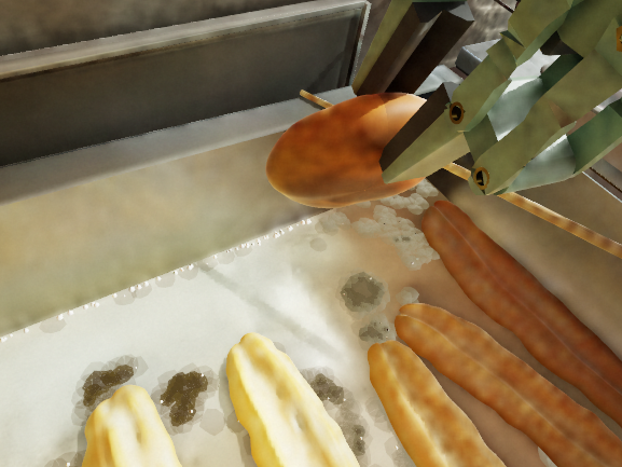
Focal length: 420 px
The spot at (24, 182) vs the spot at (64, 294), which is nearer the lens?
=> the spot at (24, 182)
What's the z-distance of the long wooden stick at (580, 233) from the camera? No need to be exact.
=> about 34 cm
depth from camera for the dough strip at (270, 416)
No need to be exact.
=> about 35 cm
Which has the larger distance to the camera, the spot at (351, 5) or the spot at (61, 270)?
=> the spot at (351, 5)
